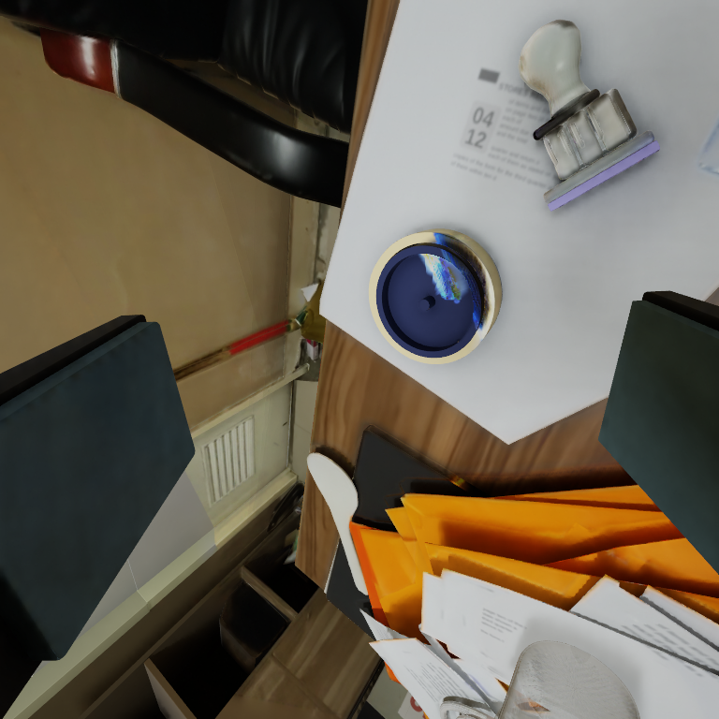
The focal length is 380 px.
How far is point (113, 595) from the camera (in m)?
1.253
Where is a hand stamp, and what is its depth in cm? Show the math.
Pixel: (587, 151)
Opposite edges: (527, 41), (606, 180)
Size in the image = sqrt((606 - 527)**2 + (180 - 41)**2) = 160 px
Physical size ~ 7.2 cm
Depth = focal length * physical size / size in the image = 380 * 7.2 / 160 = 17.1 cm
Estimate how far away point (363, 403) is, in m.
0.353
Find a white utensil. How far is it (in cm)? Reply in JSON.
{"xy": [333, 482], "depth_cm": 40.8}
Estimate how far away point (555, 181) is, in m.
0.205
